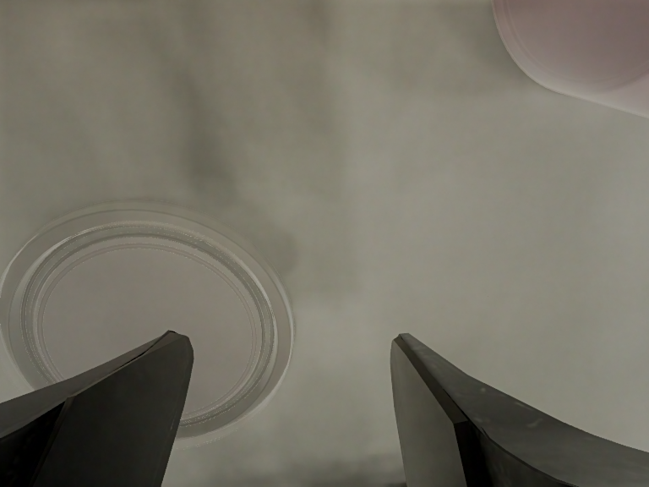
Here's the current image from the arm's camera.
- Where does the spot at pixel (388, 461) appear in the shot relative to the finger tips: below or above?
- Below.
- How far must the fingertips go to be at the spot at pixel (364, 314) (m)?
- 0.074 m.
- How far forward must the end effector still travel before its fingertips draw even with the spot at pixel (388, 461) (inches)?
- 0.7 in.
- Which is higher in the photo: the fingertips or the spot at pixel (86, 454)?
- The fingertips.
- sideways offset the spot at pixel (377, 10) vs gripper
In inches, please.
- 1.1 in to the right.
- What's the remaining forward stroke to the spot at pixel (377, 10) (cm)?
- 8.5 cm.
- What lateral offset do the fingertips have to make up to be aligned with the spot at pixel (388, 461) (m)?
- 0.042 m to the right.
